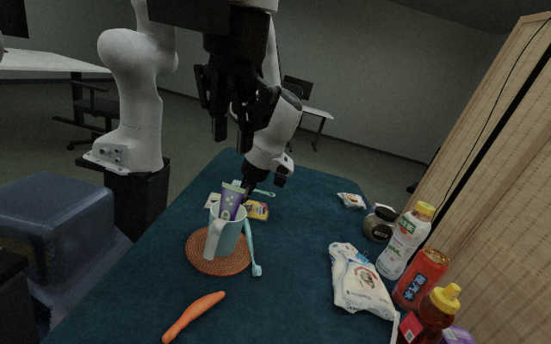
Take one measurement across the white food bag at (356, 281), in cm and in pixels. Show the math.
True size: about 10.5 cm
Edge pixels: (333, 284), (381, 279)
Size in pixels = sqrt((381 - 333)^2 + (284 - 279)^2) = 48 px
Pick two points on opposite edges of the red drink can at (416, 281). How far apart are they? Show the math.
True size: about 15.3 cm
Edge pixels: (398, 306), (439, 251)
Size in pixels = sqrt((439 - 398)^2 + (306 - 251)^2) = 69 px
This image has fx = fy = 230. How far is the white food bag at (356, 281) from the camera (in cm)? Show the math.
Distance = focal length * true size / size in pixels = 230 * 10.5 / 48 = 50.3 cm
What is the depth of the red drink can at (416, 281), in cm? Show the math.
Distance = focal length * true size / size in pixels = 230 * 15.3 / 69 = 51.0 cm
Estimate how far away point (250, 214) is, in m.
0.684
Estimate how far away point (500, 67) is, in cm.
118.1
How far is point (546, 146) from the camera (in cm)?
92.4
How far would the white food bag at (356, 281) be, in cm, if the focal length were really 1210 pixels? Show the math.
Distance = focal length * true size / size in pixels = 1210 * 10.5 / 48 = 264.7 cm
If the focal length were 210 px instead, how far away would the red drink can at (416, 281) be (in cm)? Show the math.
Distance = focal length * true size / size in pixels = 210 * 15.3 / 69 = 46.6 cm
